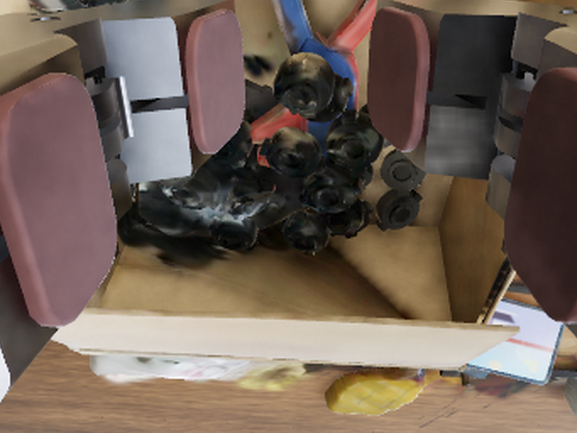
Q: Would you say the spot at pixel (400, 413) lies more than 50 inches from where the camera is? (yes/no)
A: no
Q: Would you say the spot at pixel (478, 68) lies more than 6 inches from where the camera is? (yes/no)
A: no
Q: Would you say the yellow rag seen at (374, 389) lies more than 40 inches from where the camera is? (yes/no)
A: no
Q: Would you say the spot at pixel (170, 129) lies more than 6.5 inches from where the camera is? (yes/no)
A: no
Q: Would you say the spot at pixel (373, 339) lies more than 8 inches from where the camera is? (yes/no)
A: yes
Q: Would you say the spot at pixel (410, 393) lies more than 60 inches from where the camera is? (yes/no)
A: no
